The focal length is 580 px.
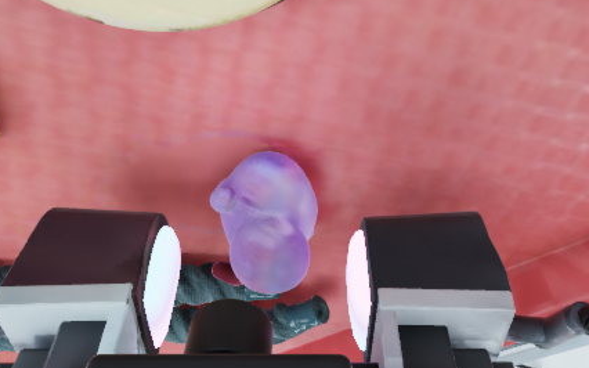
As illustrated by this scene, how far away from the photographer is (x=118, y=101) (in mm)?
145

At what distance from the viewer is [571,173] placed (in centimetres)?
15.7

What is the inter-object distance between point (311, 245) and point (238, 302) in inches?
4.11

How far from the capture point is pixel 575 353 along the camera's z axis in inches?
9.87

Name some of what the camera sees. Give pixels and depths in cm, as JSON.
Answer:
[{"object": "purple rubber duck", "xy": [270, 238], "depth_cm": 13.5}]

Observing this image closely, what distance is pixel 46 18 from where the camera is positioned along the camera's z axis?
130 mm

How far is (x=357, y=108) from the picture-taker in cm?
14.5

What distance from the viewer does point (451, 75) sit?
0.452ft

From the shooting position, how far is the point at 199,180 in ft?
0.53

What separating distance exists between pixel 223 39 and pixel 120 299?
0.06 m

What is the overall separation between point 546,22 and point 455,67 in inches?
0.86

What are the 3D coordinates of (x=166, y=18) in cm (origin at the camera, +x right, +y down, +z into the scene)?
(-2.1, -2.7, 9.3)

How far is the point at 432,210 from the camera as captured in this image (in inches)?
6.57

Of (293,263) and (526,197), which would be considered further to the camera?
(526,197)

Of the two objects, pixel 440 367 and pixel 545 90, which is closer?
pixel 440 367

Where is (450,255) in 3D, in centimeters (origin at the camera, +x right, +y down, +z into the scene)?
(3.3, 1.5, 12.1)

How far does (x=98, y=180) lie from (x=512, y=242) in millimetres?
123

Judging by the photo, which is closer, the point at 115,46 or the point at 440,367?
the point at 440,367
